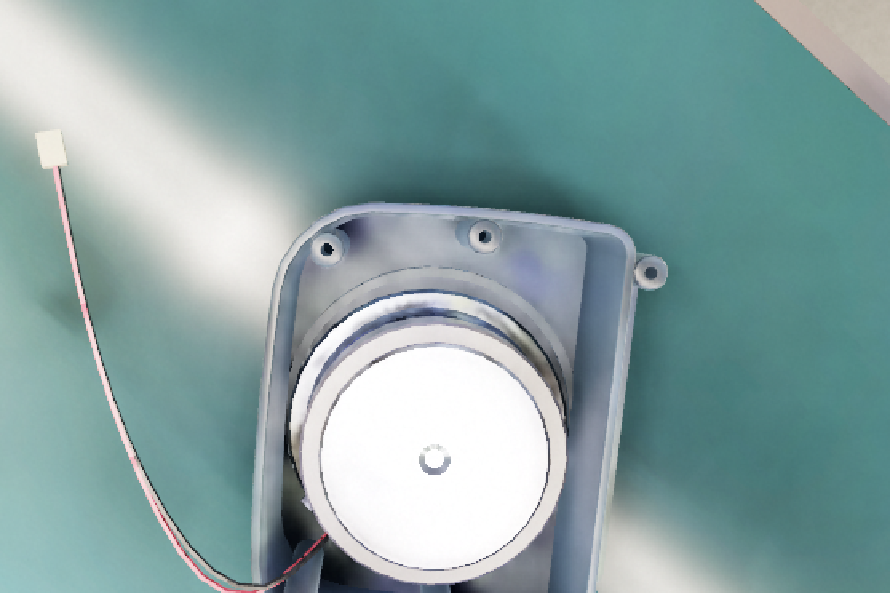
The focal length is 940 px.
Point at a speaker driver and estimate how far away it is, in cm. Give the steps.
Location: (427, 448)
Opposite edges: (428, 289), (428, 584)
Size in pixels = 584 − 289 = 295 px
Real size ≈ 5.3 cm
Distance from the camera = focal length × real size / size in pixels = 940 × 5.3 / 295 = 16.9 cm
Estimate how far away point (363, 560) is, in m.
0.159
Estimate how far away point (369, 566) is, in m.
0.159
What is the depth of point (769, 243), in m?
0.189
